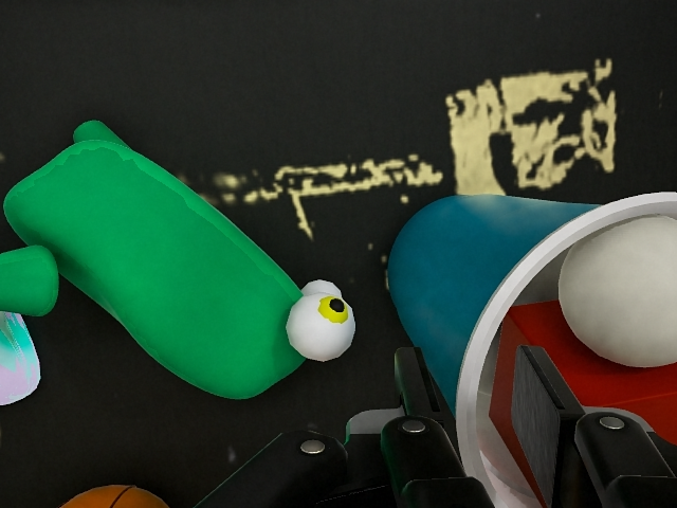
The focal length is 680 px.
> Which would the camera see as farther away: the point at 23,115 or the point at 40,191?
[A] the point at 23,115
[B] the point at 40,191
[A]
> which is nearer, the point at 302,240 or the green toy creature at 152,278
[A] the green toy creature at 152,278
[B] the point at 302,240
[A]
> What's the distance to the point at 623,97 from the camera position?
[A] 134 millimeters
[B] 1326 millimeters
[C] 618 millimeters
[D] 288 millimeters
[D]
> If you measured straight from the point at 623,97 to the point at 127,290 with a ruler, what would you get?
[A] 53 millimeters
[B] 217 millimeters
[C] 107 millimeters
[B]
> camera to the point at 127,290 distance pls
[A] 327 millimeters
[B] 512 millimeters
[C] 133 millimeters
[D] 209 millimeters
[D]
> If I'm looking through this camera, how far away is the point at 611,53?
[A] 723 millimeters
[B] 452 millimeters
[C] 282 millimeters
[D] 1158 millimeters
[C]
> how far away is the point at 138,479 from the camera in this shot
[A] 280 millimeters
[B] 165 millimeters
[A]
